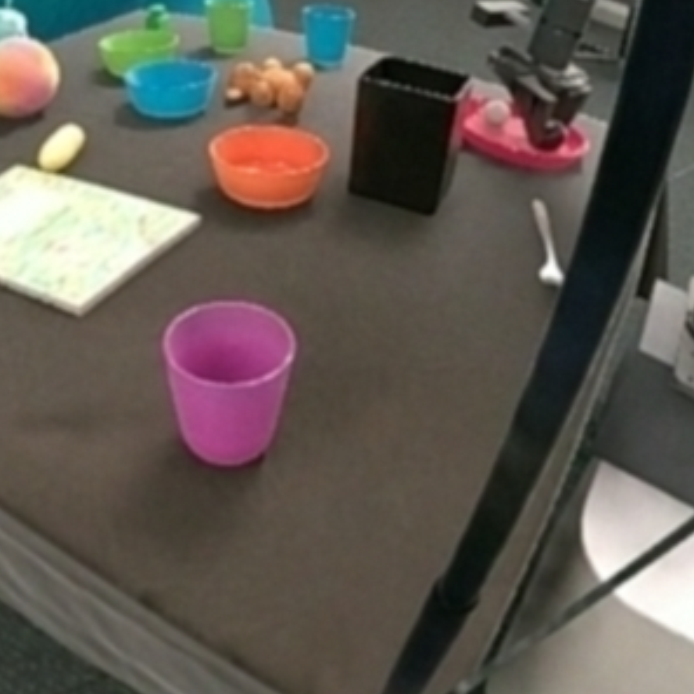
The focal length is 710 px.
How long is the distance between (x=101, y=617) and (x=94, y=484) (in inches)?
4.33

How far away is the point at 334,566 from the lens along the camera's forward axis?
40.0cm

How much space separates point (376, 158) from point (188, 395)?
39.4cm

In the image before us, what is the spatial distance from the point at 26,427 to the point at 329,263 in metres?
0.303

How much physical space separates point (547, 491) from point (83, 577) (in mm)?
312

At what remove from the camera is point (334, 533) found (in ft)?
1.372

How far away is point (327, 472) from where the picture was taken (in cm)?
45.4

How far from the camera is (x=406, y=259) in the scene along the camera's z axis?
0.658 meters

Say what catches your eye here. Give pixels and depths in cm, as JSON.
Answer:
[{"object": "black bin", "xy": [402, 167], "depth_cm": 69.8}, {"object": "blue cup", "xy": [322, 33], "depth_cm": 102.4}, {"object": "purple cup", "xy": [212, 392], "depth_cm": 38.6}]

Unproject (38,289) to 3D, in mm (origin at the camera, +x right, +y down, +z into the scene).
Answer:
(-251, -53, 550)

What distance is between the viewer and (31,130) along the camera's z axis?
2.671 feet

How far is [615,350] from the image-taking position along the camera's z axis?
155.0cm

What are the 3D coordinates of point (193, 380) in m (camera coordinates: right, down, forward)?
(-0.084, 0.018, 0.383)

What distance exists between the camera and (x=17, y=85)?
784 mm

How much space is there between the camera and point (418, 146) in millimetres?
678
